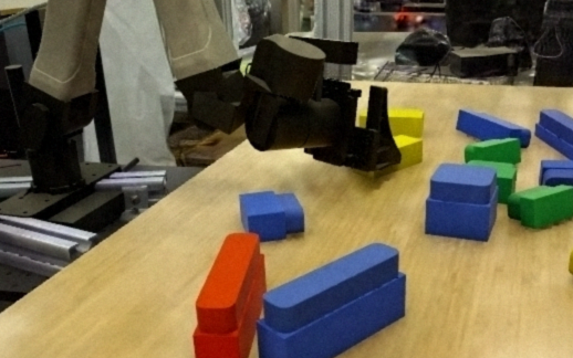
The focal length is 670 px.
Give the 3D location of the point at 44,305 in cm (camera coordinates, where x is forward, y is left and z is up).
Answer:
(58.3, 20.9, -11.0)

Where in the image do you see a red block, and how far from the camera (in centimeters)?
(242, 276), 49.0 centimeters

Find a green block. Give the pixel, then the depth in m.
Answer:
(538, 204), 0.671 m

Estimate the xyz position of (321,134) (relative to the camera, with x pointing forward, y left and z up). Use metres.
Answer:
(0.768, -0.040, 0.051)

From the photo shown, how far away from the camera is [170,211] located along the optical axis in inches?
30.50

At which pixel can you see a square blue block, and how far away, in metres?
(471, 196), 0.650 metres

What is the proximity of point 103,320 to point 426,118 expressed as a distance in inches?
28.06

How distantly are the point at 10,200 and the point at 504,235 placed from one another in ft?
1.991

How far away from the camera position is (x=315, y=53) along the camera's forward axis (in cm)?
71.3

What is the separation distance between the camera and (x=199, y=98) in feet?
2.433

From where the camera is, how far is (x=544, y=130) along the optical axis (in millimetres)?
956

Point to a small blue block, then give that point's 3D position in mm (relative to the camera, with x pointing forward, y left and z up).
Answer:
(266, 217), at (673, 20, -38)

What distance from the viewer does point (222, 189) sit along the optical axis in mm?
836

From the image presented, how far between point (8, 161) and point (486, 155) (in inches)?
33.87

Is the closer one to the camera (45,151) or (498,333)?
(498,333)

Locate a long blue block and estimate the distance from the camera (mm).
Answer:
(556,123), 919 mm

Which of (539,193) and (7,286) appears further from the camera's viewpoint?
(7,286)

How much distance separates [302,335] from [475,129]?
621 mm

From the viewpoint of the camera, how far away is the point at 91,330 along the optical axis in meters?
0.540

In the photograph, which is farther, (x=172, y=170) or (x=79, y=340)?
(x=172, y=170)

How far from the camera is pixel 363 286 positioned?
0.493m

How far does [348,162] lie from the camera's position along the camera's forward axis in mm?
795
